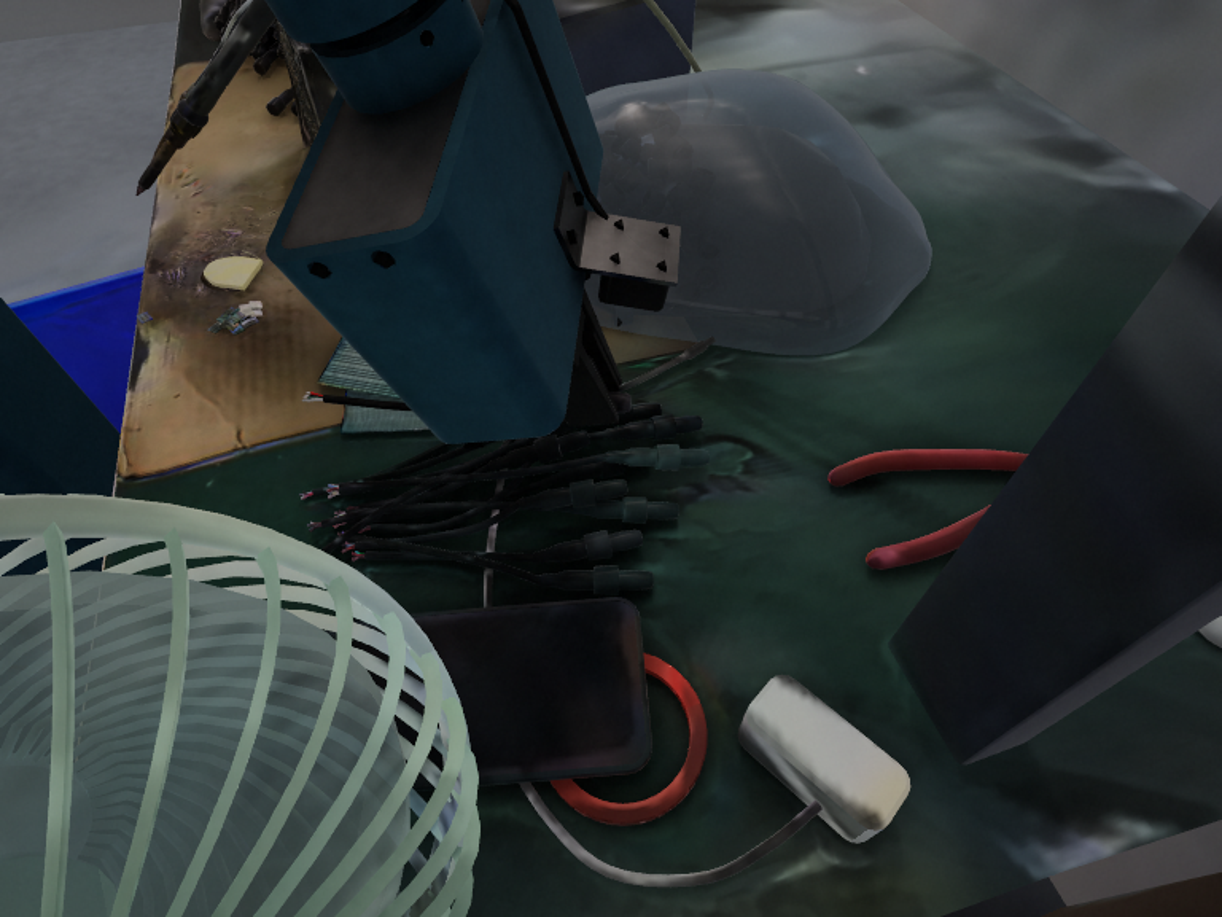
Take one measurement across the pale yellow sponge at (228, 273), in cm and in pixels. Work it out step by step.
Real span ≈ 3.8 cm
Endpoints: (202, 273), (256, 273)
Span in the image = 256 − 202 = 54 px
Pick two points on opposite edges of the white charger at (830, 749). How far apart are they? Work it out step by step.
Real span ≈ 3.8 cm
Endpoints: (794, 794), (851, 725)
Span in the image = √((851 − 794)² + (794 − 725)²) = 89 px
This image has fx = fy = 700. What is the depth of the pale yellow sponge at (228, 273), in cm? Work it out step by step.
Distance = focal length × real span / span in the image = 700 × 3.8 / 54 = 49.3 cm
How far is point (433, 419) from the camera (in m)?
0.22
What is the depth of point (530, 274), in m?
0.20
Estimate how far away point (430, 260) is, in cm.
15.8
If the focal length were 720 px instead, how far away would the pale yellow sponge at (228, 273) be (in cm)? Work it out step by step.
Distance = focal length × real span / span in the image = 720 × 3.8 / 54 = 50.7 cm
